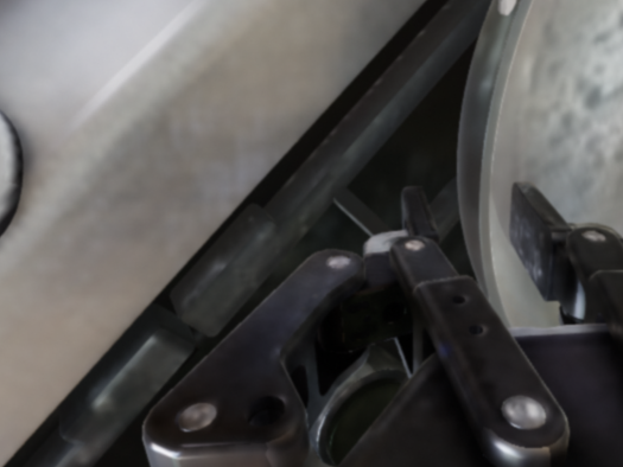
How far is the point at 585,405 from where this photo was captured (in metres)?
0.076

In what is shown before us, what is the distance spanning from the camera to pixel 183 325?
20.9 centimetres

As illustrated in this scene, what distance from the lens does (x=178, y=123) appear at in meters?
0.176

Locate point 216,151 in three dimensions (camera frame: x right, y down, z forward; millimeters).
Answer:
(-31, -31, 185)

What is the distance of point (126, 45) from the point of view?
6.74 inches

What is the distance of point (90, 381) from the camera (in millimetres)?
203

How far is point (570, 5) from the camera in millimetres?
197

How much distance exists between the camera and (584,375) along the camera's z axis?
0.268ft

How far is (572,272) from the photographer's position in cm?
11.9

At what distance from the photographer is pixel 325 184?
0.660 ft

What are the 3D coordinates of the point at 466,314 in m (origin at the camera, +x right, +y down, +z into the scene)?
(0.028, 0.014, 0.089)

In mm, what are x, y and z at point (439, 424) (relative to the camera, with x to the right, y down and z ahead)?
(20, 28, 77)
